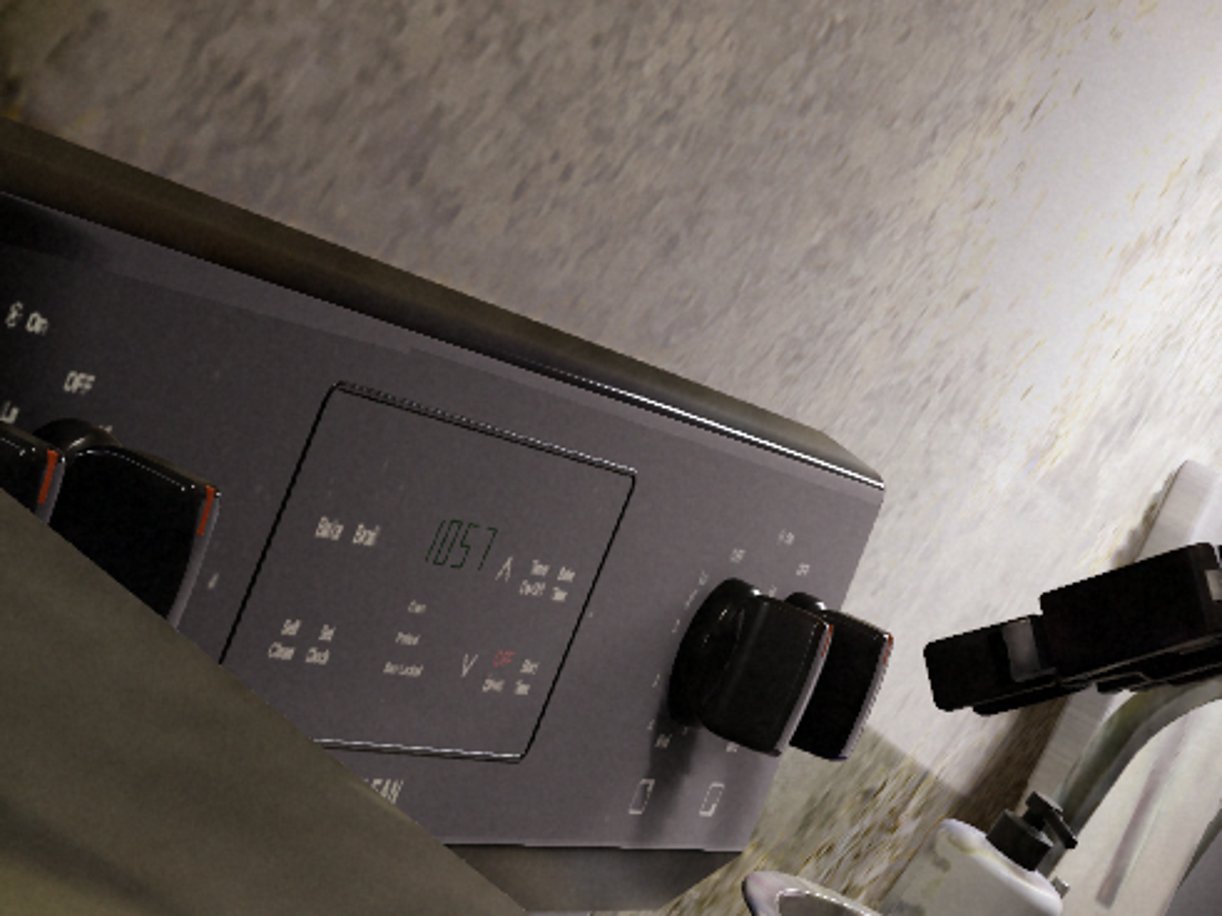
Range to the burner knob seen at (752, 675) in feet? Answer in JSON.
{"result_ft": 4}
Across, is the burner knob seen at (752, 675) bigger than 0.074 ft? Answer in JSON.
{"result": true}
